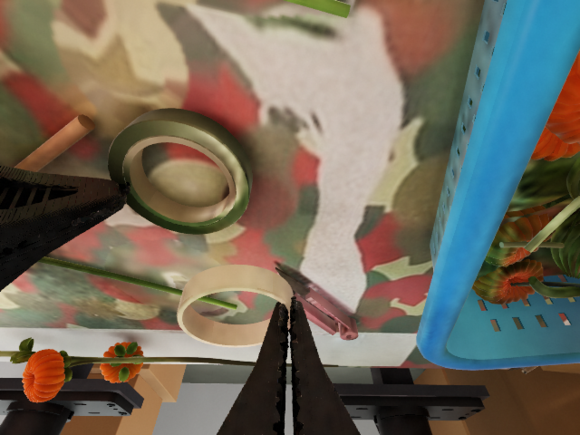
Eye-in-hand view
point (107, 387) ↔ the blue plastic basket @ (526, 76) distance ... 0.45 metres
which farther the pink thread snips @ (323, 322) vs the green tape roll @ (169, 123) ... The pink thread snips
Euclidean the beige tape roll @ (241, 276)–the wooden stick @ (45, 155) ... 0.11 metres
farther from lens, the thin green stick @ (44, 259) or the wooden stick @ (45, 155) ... The thin green stick
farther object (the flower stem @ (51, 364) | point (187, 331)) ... The flower stem @ (51, 364)
